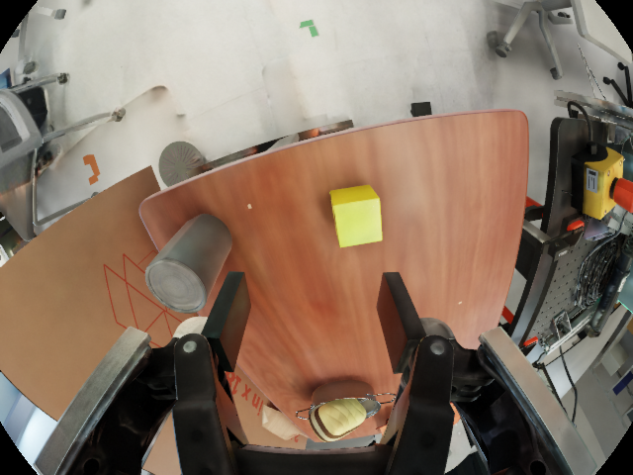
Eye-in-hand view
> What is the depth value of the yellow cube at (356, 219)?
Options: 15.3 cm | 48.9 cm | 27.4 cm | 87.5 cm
15.3 cm
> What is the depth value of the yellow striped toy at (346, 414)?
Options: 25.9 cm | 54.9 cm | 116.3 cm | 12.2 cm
25.9 cm
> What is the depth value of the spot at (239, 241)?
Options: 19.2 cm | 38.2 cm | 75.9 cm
19.2 cm
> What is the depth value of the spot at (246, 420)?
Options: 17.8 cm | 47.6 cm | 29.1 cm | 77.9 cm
29.1 cm
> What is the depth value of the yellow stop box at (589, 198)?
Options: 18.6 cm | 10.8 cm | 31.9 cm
18.6 cm
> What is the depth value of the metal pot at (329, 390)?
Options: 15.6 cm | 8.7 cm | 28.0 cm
28.0 cm
